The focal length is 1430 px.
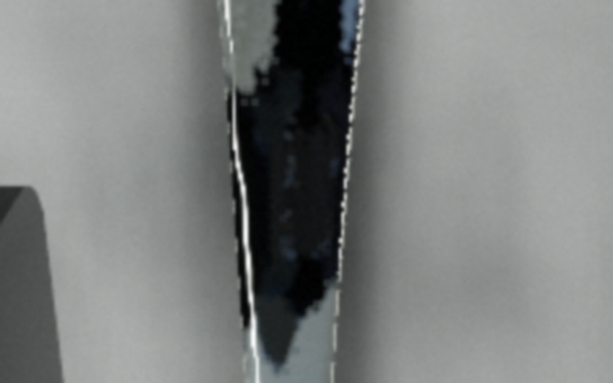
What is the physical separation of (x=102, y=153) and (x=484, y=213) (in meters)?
0.028

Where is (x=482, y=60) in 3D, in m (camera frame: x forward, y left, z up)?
(0.099, -0.012, 0.009)

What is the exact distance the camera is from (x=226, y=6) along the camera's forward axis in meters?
0.094

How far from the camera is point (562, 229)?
104 millimetres

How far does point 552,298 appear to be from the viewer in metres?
0.106

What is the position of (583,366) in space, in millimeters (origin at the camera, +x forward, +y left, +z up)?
(108, -21, -13)

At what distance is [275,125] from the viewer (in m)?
0.095

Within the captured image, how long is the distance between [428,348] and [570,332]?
1.1 cm

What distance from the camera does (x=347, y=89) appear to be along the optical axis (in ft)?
0.310

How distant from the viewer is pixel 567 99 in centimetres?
10.0

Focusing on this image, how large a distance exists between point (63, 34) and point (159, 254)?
18 millimetres

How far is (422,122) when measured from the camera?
0.333 feet

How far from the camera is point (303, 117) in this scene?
3.73 inches

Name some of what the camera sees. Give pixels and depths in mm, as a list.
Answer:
- silver spoon (288, 104): 95 mm
